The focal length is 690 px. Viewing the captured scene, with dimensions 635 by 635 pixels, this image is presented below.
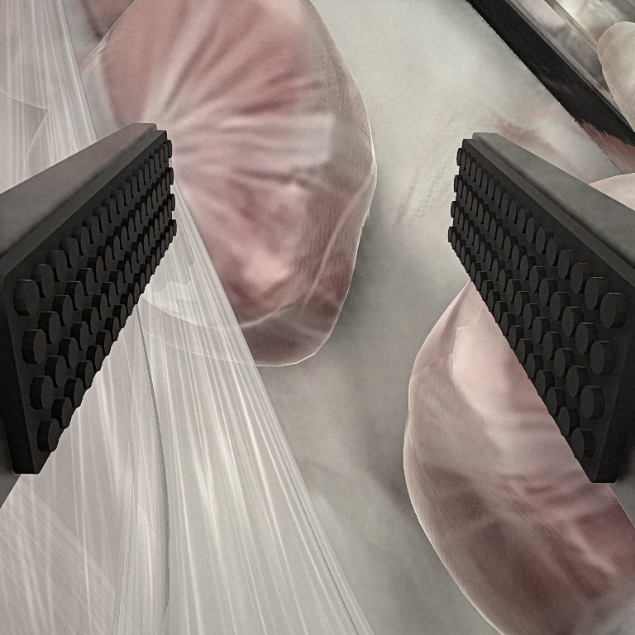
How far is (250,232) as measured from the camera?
0.182 m

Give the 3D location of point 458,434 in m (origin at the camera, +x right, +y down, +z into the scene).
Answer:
(0.035, 0.029, 0.168)

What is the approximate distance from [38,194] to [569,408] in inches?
2.43

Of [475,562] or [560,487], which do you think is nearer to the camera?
[560,487]

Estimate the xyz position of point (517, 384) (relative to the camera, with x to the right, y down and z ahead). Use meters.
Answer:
(0.046, 0.015, 0.158)

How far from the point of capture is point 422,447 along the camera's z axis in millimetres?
190

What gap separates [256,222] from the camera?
183mm

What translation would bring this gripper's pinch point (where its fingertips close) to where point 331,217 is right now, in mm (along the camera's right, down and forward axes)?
(5, -4, 64)

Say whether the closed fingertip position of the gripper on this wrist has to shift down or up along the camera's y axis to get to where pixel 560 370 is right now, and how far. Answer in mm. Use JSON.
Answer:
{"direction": "down", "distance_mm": 30}

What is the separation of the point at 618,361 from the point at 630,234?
16mm

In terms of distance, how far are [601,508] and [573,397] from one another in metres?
0.100

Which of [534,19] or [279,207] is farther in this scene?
[534,19]

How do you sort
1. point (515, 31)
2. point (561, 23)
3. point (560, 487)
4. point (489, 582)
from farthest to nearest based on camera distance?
point (515, 31) → point (561, 23) → point (489, 582) → point (560, 487)

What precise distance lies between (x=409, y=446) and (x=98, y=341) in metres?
0.144

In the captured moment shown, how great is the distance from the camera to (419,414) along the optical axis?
18.7 cm

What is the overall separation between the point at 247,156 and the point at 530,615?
139 millimetres

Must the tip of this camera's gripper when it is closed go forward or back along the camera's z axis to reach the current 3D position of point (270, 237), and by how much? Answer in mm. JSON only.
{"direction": "forward", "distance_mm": 53}

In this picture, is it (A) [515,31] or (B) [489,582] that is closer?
(B) [489,582]

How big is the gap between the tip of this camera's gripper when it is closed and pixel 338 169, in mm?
62

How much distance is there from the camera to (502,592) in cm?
17.8

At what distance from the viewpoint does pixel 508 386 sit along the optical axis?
0.158 meters

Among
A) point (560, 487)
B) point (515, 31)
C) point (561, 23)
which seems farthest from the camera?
point (515, 31)

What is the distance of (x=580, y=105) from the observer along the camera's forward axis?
0.307m

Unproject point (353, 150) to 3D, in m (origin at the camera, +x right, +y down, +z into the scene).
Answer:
(0.010, -0.047, 0.192)

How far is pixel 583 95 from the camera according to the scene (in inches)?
11.46

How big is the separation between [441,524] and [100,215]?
145mm

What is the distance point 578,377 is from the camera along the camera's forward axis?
0.221 feet
